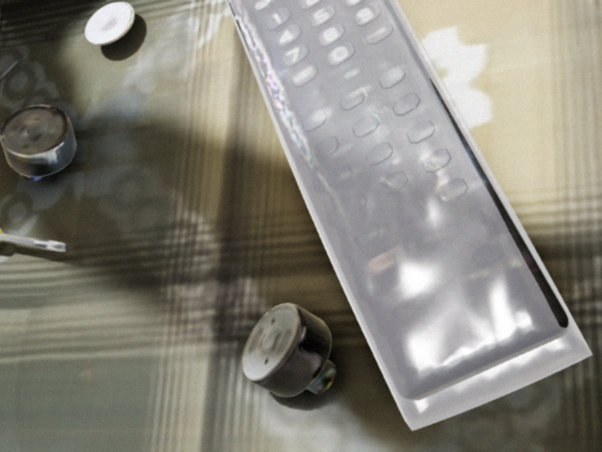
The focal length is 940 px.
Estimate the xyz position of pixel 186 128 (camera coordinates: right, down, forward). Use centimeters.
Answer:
(-4.2, -3.5, 33.9)

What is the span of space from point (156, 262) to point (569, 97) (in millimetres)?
145

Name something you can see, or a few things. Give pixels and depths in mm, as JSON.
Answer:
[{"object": "grey rumble motor", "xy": [40, 131], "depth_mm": 342}, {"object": "grey remote", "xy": [510, 327], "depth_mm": 247}]

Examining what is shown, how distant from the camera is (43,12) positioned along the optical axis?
1.285 feet

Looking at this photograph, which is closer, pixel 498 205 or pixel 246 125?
pixel 498 205

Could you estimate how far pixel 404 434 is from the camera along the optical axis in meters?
0.267

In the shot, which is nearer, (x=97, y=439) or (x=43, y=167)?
(x=97, y=439)

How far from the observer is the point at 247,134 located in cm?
32.7

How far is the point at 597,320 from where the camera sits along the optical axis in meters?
0.258

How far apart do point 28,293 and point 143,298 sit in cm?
5.0

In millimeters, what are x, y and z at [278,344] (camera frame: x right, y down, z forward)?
(-6, 34, 272)

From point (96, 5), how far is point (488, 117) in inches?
6.90

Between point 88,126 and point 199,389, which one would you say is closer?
point 199,389

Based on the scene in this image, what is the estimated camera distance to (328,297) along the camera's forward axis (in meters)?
0.292

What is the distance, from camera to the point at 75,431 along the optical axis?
12.26 inches

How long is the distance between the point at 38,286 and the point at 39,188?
0.040 m

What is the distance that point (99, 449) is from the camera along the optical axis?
0.305 m

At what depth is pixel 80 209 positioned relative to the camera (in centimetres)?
34.5
